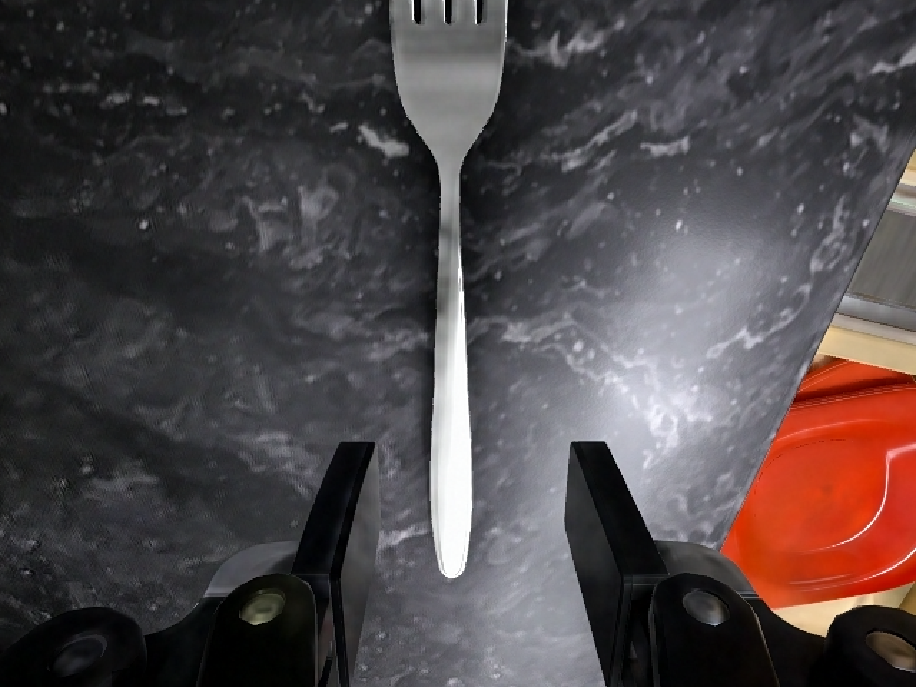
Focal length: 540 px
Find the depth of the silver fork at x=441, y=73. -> about 5.0 in
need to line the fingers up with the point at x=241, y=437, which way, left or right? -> left
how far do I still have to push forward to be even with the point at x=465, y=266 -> about 1.8 in
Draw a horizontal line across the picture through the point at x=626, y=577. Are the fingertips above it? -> yes
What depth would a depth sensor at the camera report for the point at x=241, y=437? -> about 6.3 in
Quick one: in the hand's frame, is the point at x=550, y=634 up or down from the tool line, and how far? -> down by 3.7 in
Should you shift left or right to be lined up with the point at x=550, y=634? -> right
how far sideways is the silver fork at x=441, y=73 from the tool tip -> left by 0.3 in
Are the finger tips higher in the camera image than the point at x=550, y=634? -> yes
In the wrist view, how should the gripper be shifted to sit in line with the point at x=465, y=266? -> left by 0.0 in, up by 1.4 in
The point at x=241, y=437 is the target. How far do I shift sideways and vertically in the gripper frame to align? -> left by 2.7 in, down by 0.6 in
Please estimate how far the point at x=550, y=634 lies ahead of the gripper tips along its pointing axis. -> about 1.8 in
